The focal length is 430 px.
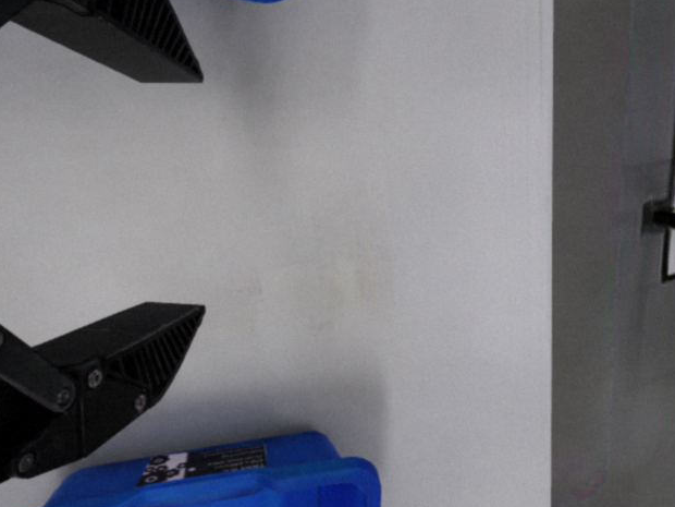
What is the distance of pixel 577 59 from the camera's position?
117.6cm

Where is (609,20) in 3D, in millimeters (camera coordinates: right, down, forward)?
(754, -646, 1170)

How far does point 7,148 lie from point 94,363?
21.6cm

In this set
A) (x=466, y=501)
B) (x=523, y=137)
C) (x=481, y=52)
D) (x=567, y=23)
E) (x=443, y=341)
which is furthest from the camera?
(x=567, y=23)

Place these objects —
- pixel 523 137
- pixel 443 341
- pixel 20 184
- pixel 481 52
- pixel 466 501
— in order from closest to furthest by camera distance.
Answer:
pixel 20 184 < pixel 481 52 < pixel 523 137 < pixel 443 341 < pixel 466 501

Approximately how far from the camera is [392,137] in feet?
1.056

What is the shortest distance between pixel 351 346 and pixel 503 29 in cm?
27.2

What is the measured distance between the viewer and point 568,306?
1396 mm

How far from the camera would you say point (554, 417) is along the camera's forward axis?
1.510 meters

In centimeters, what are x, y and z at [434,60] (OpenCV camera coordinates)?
(7.2, -14.1, 31.5)

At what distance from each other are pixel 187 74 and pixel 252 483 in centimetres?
24.6

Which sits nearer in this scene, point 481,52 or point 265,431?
point 481,52

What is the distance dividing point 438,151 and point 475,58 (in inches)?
2.86

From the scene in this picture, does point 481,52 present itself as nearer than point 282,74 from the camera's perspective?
No

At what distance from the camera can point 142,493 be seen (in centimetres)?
26.6

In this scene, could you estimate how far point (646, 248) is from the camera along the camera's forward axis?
141.9cm

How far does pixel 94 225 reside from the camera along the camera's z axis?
0.941 feet

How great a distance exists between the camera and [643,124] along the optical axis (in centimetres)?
128.9

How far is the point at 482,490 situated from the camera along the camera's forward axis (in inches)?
17.29

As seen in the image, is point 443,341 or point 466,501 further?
point 466,501

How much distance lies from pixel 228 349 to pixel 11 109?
200 mm

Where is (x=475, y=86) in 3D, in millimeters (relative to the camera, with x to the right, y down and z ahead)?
(106, -128, 328)

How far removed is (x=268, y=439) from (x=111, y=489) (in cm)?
10.7
